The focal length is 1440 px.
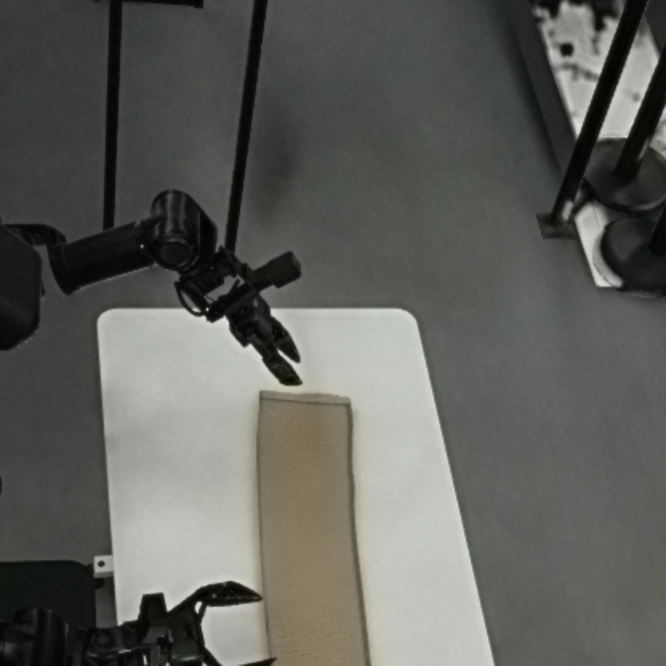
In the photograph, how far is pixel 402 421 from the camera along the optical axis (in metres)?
2.606

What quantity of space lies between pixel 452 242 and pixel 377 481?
5.621 ft

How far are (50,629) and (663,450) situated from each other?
2.167 meters

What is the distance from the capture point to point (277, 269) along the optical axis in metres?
2.375

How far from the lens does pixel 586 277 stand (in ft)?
13.500

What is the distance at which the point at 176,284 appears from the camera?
2379 mm

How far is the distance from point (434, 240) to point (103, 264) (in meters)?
1.911

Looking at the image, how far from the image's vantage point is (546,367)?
3856 millimetres

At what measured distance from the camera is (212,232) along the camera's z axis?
2.390 meters

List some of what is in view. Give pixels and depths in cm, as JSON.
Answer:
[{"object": "long brown towel", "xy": [316, 633], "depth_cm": 227.8}]

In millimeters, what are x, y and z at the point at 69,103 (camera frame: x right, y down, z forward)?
(-737, -637, 4256)

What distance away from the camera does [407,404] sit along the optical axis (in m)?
2.636

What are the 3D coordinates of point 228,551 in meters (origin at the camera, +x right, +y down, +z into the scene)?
(-0.173, 0.359, 2.370)

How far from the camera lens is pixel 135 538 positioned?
93.03 inches
